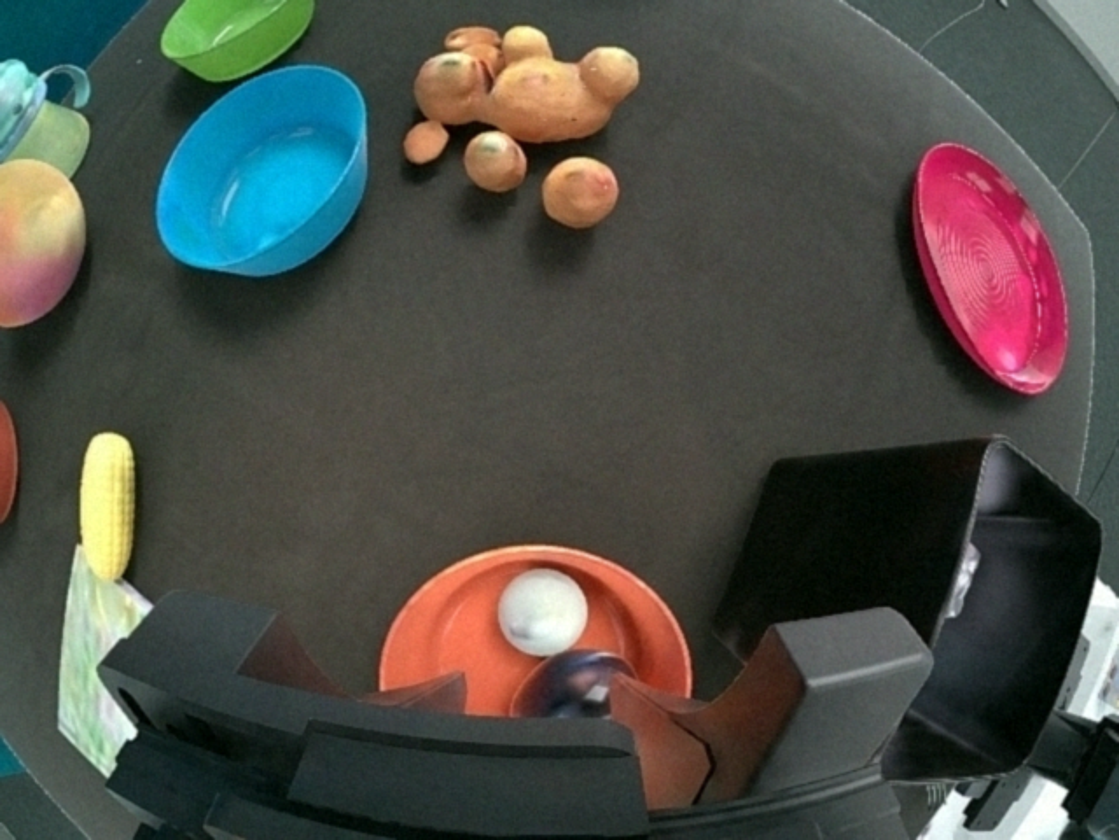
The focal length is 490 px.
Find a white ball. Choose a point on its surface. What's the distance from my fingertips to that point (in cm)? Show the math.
Where the fingertips would meet: pixel (538, 683), depth ≈ 14.4 cm
White ball: pixel (551, 606), depth ≈ 17.0 cm
Forward = object depth - fingertip depth = 17.0 - 14.4 = 2.6 cm
Right of the fingertips ≈ 0.4 cm
Down from the fingertips ≈ -1.8 cm
Total distance = sqrt(forward^2 + right^2 + down^2) = sqrt(2.6^2 + 0.4^2 + (-1.8)^2) = 3.2 cm
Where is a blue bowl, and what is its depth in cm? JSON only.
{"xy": [226, 189], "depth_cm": 20.8}
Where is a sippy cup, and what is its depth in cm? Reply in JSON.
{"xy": [69, 172], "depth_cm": 19.9}
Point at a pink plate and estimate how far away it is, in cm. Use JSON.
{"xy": [960, 233], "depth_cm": 24.2}
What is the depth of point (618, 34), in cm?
24.1
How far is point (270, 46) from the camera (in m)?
0.21
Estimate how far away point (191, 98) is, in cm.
22.1
